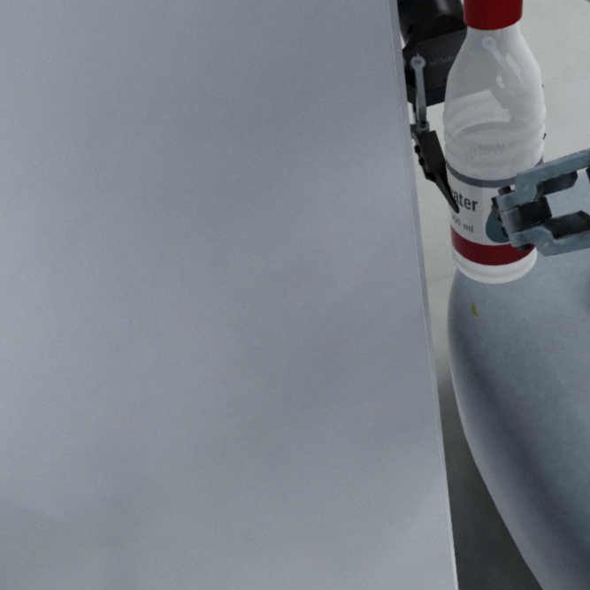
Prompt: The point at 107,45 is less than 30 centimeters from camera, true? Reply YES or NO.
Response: YES

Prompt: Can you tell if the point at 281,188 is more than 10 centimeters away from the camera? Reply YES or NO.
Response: YES

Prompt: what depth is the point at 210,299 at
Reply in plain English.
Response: Estimated at 23.1 centimeters.

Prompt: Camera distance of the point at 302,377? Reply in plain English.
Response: It's 27.4 centimeters away.

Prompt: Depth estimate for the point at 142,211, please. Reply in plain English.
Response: The point at 142,211 sits about 19.9 centimeters away.

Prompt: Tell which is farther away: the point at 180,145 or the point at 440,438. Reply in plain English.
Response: Looks like the point at 440,438.

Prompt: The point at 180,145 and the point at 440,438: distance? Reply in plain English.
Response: That's roughly 21.9 centimeters.

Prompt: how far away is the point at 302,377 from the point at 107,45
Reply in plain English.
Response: Straight line: 15.6 centimeters.

